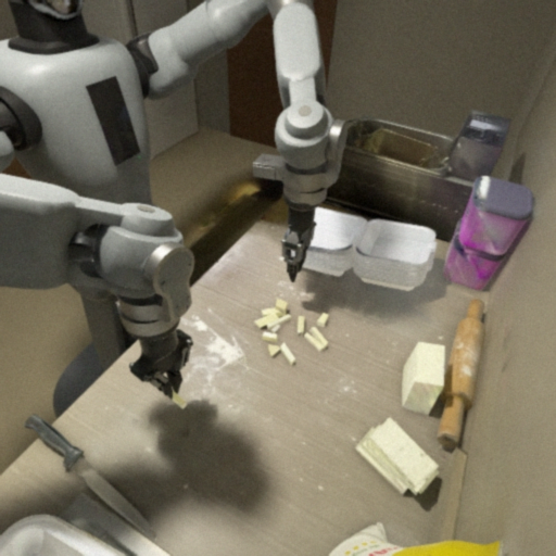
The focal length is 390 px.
Give me the depth of the wooden rolling pin located at (x=466, y=346).
=> ~72.3 centimetres.
Please tell me the depth of point (x=319, y=100) as seen from the camera.
=> ~61.0 centimetres.
Compare the depth of point (x=111, y=344) and the dark handled knife located at (x=84, y=466); which is closer to the camera?
=> The dark handled knife located at (x=84, y=466).
Point (x=25, y=430) is how far from the camera?
=> ~155.9 centimetres.
Let me know the depth of point (x=394, y=551).
=> ~43.4 centimetres.
What is the distance between the camera and point (x=310, y=123)?
=> ~55.5 centimetres.
